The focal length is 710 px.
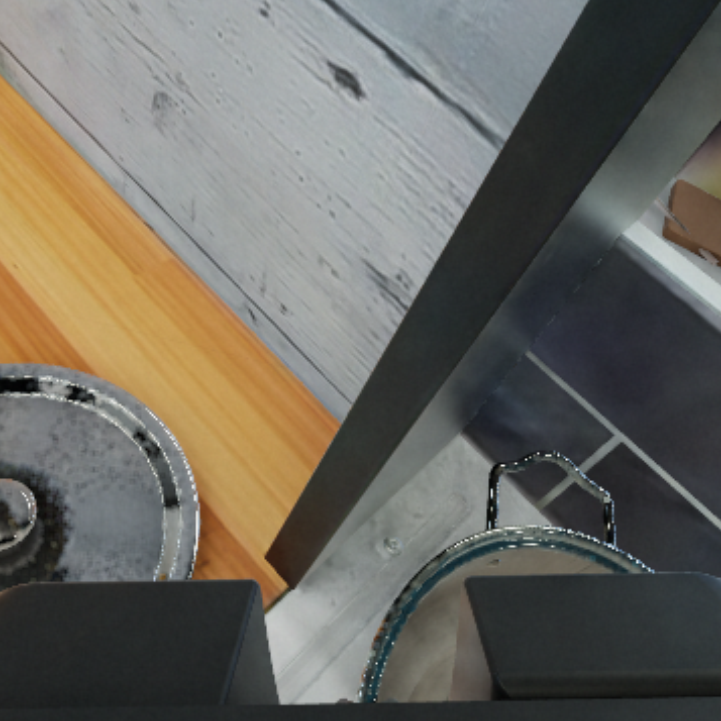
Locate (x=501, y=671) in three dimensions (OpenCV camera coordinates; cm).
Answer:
(0.8, 1.8, 4.4)

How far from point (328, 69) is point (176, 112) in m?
0.07

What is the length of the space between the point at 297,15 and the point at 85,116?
0.404ft

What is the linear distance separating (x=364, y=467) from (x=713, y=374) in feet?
0.28

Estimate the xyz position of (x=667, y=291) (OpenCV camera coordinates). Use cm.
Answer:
(7.2, -1.7, 16.6)

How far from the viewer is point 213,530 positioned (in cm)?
20.3

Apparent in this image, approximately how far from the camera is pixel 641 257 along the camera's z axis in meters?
0.17

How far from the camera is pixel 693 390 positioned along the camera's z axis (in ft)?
0.57

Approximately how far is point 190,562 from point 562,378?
11.2 centimetres

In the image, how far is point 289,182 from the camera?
7.64 inches

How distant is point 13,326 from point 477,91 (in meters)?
0.16

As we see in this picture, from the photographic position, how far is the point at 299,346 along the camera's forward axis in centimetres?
22.9

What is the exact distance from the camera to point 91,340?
224 millimetres

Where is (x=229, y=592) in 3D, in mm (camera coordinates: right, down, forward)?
(-9, 16, 51)

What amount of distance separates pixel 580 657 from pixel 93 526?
0.17 metres

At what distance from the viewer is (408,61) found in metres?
0.15

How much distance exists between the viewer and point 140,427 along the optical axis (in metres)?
0.21

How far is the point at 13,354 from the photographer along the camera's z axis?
21.4 centimetres
